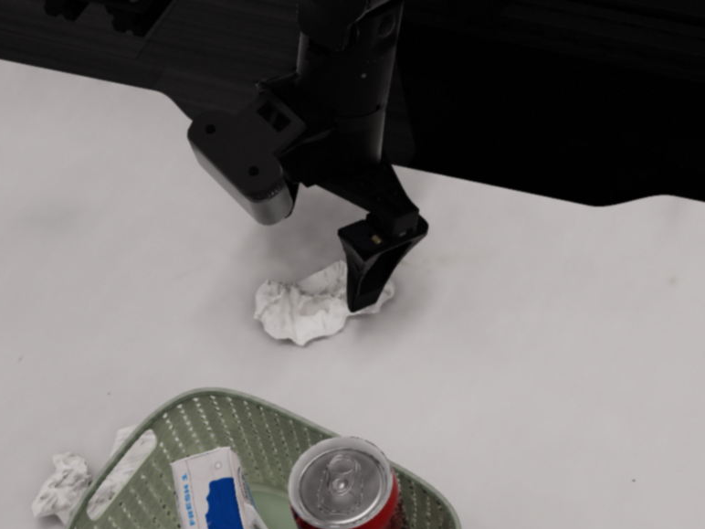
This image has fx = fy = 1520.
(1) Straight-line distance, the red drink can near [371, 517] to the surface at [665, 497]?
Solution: 9.2 in
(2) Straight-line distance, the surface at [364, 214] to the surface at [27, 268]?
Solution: 9.8 in
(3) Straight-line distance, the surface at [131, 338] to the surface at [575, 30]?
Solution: 16.9 in
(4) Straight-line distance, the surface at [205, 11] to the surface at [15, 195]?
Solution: 50.3 in
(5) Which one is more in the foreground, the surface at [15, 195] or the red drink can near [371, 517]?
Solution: The red drink can near [371, 517]
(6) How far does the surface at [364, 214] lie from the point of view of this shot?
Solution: 42.9 in
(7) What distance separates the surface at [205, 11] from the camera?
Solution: 94.0 in
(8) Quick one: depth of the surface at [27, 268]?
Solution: 43.7 in
